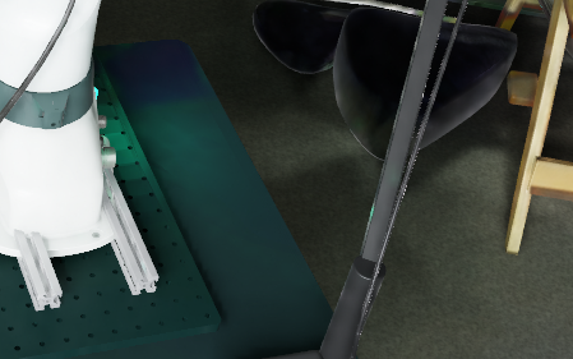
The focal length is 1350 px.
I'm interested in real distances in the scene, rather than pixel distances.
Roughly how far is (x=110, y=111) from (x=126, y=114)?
0.028 meters

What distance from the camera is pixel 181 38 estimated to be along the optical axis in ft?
11.474

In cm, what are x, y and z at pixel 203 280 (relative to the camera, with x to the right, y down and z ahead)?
(-8.9, 10.8, 144.5)

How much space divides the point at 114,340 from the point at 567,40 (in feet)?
6.844

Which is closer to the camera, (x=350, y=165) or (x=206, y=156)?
(x=206, y=156)

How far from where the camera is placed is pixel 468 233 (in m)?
3.203

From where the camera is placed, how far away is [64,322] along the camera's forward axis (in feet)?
4.408

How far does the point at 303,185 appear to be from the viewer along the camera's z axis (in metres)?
3.198

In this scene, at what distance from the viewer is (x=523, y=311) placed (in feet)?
10.040

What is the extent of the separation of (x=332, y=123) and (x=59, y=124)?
6.704ft

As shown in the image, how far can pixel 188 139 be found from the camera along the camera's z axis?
1.599 meters

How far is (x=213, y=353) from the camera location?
1377mm

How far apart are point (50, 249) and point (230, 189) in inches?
10.03

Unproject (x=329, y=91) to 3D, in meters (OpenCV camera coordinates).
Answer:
(0.109, -0.224, 3.470)

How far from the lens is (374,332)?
2.918 meters
